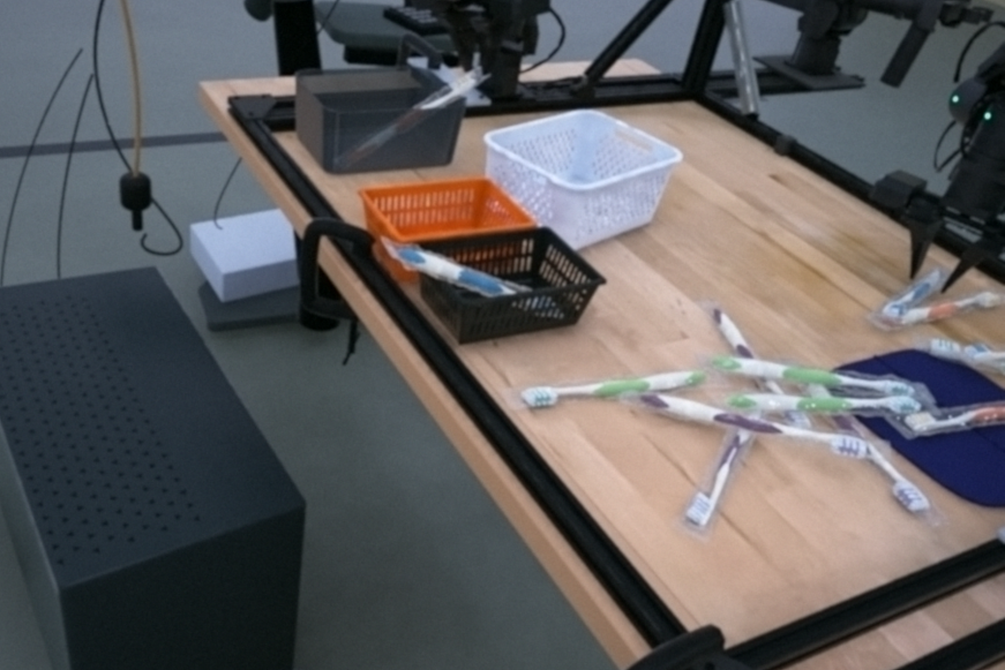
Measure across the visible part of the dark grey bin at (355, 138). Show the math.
Physical span ≈ 20.2 cm
Edges: (296, 123), (462, 117)
Span in pixels = √((462 - 296)² + (123 - 117)²) = 166 px
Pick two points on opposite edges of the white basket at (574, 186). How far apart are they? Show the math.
Physical span ≈ 21.6 cm
Edges: (490, 131), (653, 213)
Span in pixels = √((653 - 490)² + (213 - 131)²) = 182 px
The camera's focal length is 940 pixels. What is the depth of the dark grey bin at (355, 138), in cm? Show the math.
Depth = focal length · physical span / span in pixels = 940 · 20.2 / 166 = 114.4 cm
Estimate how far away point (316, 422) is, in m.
1.905
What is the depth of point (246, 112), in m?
1.174
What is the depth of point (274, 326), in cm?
215.5
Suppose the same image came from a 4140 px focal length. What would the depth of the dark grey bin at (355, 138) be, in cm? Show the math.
Depth = focal length · physical span / span in pixels = 4140 · 20.2 / 166 = 503.8 cm
